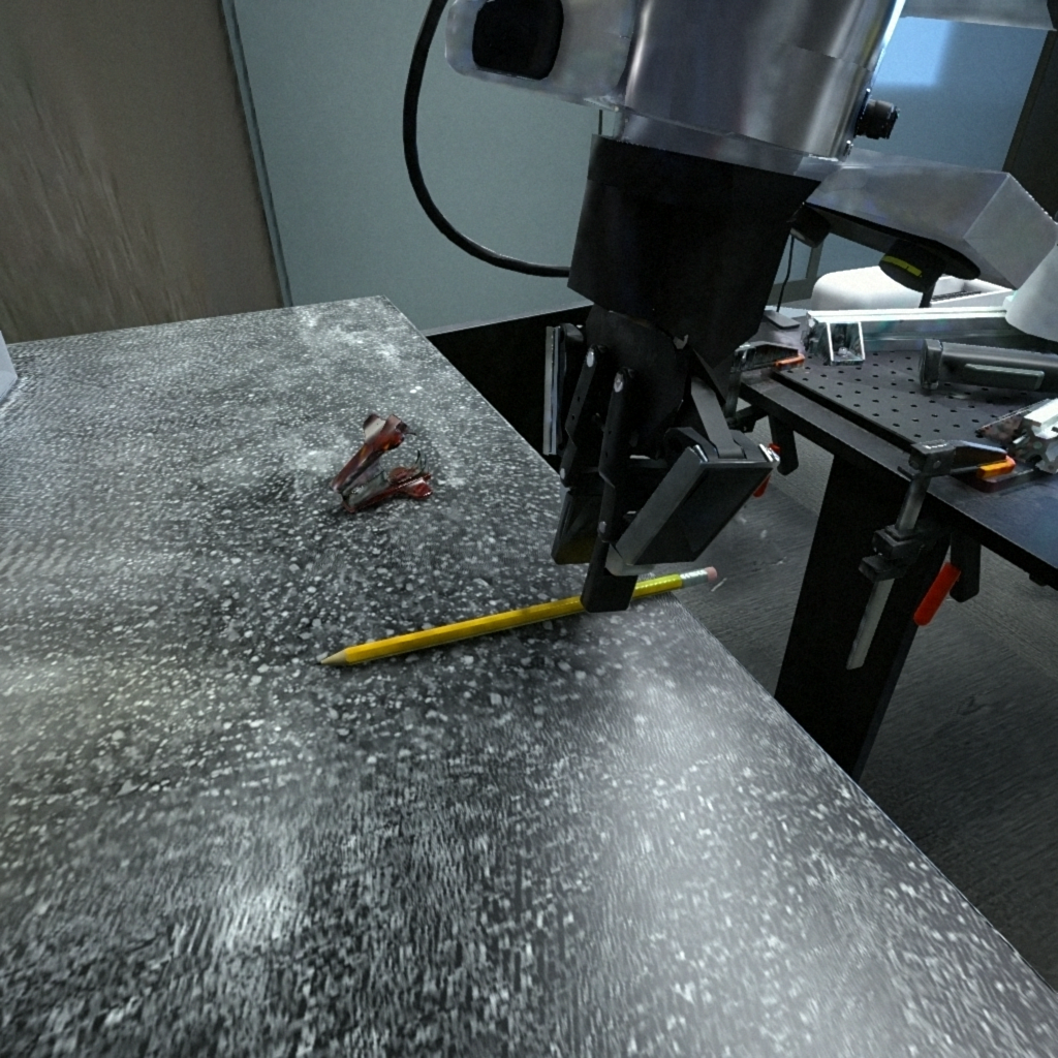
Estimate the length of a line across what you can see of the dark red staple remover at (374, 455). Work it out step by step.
True span ≈ 4.8 cm
Edges: (367, 416), (383, 497)
Span in the image = sqrt((383 - 367)^2 + (497 - 416)^2) = 83 px
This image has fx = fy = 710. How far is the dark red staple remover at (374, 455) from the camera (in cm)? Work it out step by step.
Distance = focal length * true span / span in the image = 710 * 4.8 / 83 = 41.1 cm
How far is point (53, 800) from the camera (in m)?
0.252
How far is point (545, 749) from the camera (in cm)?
26.8
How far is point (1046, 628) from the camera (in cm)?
158.0
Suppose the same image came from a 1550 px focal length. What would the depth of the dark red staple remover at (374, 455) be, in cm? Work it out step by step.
Distance = focal length * true span / span in the image = 1550 * 4.8 / 83 = 89.6 cm
